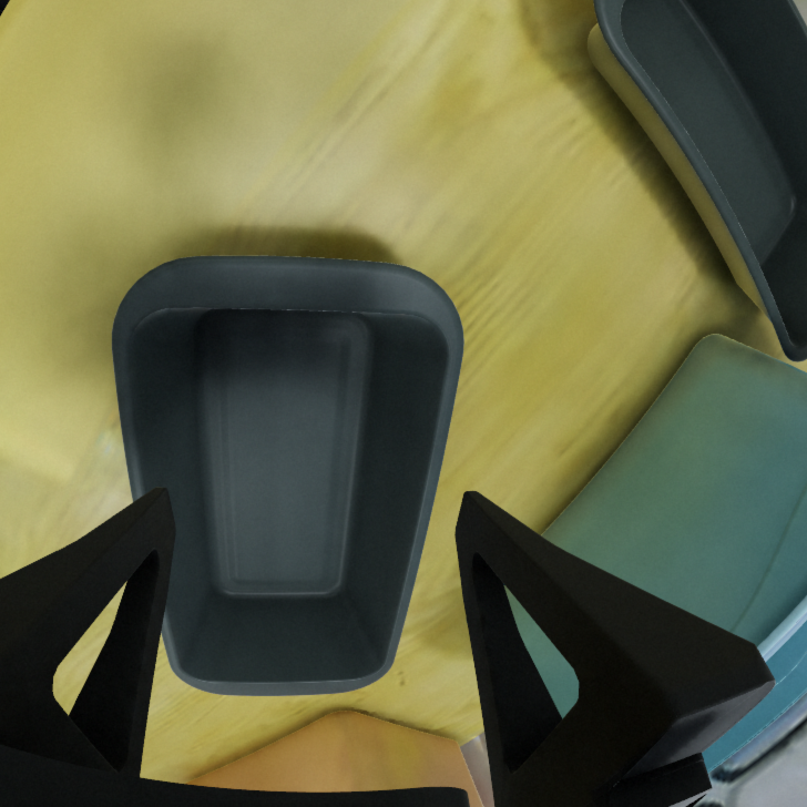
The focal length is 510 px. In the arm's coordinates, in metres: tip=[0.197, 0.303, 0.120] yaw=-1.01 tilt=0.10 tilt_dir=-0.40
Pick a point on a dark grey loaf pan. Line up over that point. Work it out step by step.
Dark grey loaf pan: at (697, 36)
Going straight down, the gripper lands at: (293, 325)
Offset right in the image ≈ 0.216 m
Offset up in the image ≈ 0.175 m
Image right, in the arm's axes = (cos(yaw), sin(yaw)) = (cos(-1.01), sin(-1.01)) = (0.532, -0.847)
Image up, in the arm's axes = (-sin(yaw), cos(yaw)) = (0.847, 0.532)
Move = offset right × image right + offset up × image up = 0.216 × (0.532, -0.847) + 0.175 × (0.847, 0.532) = (0.263, -0.090) m
Target = tip + move = (0.197, 0.303) + (0.263, -0.090) = (0.460, 0.213) m
Distance to move = √(0.263² + (-0.090)²) = 0.278 m
Lined up before moving (within 0.02 m)? 0.278 ≥ 0.02, so no
